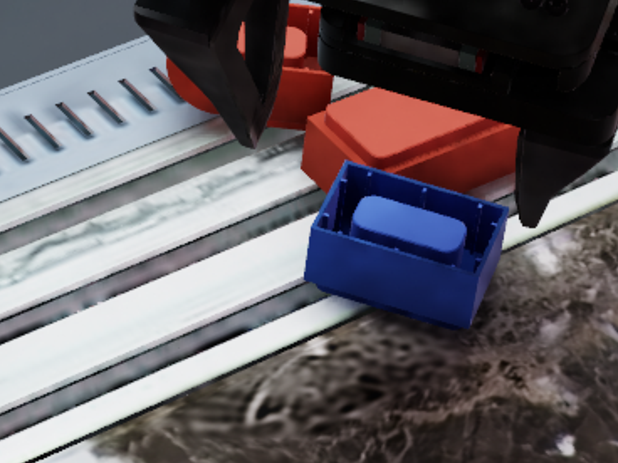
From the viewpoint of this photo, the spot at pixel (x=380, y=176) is 92.9 cm away.
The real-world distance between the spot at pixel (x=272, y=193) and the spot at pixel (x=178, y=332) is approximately 6.6 cm.
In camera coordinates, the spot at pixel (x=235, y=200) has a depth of 95.0 cm.
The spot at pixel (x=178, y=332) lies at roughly 90.6 cm from the camera.
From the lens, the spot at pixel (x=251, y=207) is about 94.8 cm away.
